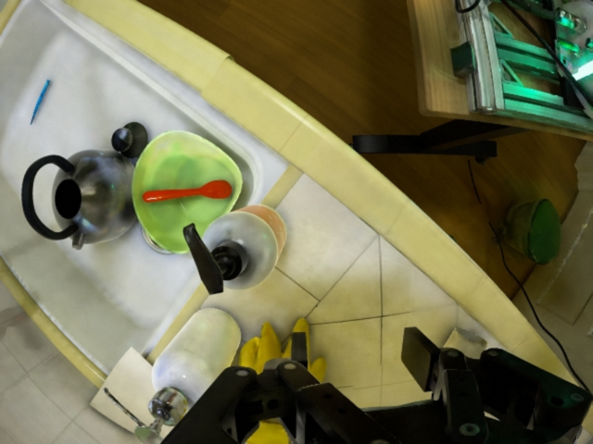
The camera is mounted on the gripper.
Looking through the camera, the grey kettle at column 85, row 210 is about 425 millimeters away.
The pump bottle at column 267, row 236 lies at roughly 237 millimeters from the camera.
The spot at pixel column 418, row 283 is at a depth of 357 millimeters.
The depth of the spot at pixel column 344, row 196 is 344 millimeters.
